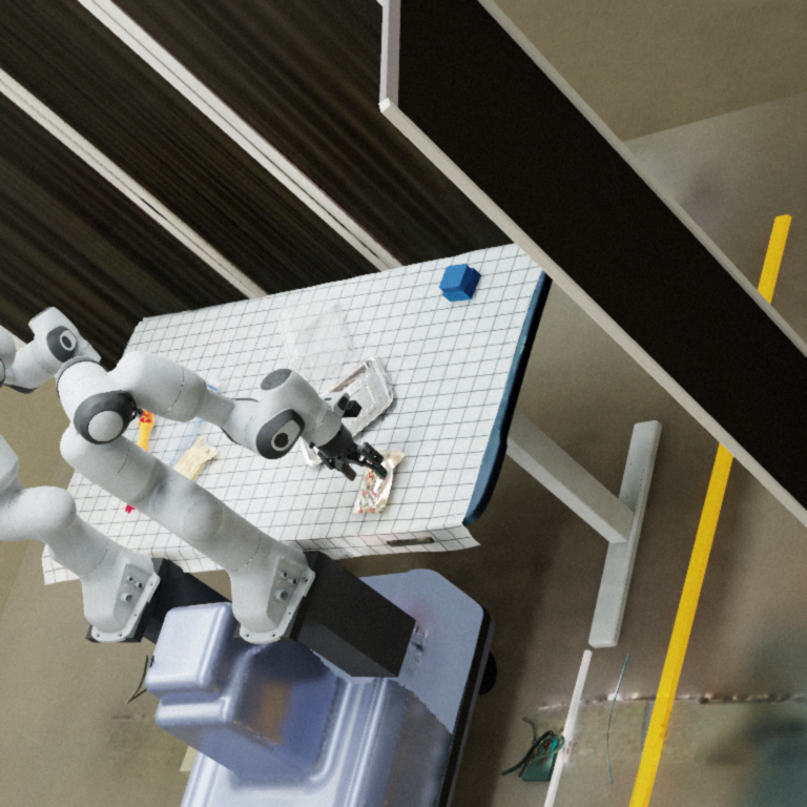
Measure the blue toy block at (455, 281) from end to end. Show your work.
Real span ≈ 7.8 cm
Opposite edges: (443, 276), (474, 290)
Span in pixels = √((474 - 443)² + (290 - 276)²) = 34 px
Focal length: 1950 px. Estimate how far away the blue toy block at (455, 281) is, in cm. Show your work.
Depth = focal length · real span / span in pixels = 1950 · 7.8 / 34 = 447.4 cm
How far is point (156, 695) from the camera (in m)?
4.269
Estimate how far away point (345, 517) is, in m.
4.179
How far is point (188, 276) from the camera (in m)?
5.459
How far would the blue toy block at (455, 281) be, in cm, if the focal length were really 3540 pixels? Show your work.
Depth = focal length · real span / span in pixels = 3540 · 7.8 / 34 = 812.1 cm
